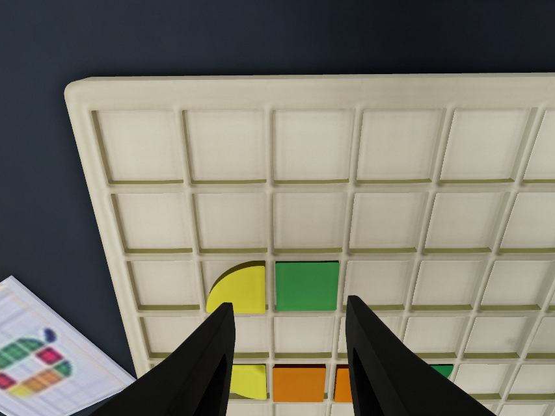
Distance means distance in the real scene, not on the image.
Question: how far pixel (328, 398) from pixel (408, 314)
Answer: Roughly 2.5 in.

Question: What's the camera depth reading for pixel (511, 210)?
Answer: Roughly 5.0 in.

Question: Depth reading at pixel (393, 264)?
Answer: Roughly 5.6 in.

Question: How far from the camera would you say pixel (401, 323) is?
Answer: Roughly 6.0 in.

